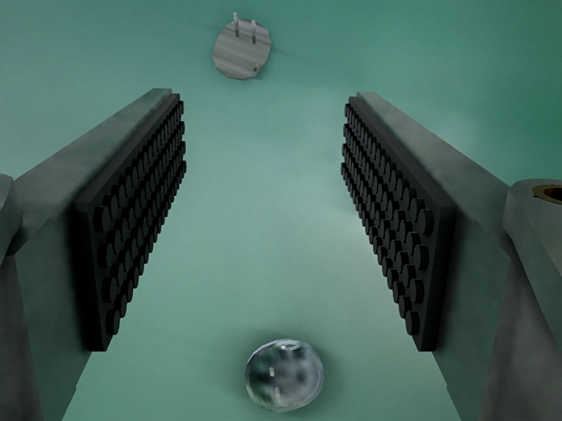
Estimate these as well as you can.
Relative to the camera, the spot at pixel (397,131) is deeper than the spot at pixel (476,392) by 37 mm.
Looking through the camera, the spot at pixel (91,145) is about 81 mm away.
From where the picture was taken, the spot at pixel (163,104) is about 114 mm away.
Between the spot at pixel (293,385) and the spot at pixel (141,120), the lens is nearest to the spot at pixel (141,120).
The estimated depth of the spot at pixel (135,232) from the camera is 81 mm.
